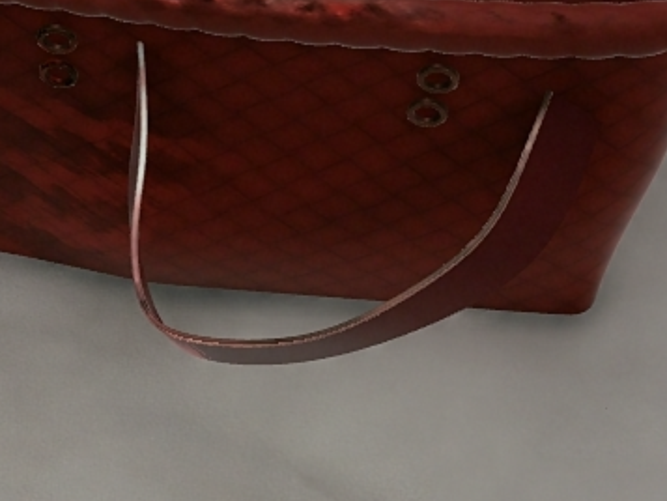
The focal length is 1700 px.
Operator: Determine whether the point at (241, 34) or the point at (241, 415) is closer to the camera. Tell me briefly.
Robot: The point at (241, 34), by the look of it.
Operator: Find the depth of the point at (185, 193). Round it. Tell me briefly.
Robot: Maybe 51 cm.
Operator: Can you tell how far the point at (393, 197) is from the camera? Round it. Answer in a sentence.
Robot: That's 51 cm.
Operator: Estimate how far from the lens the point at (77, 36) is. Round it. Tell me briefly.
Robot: 46 cm.
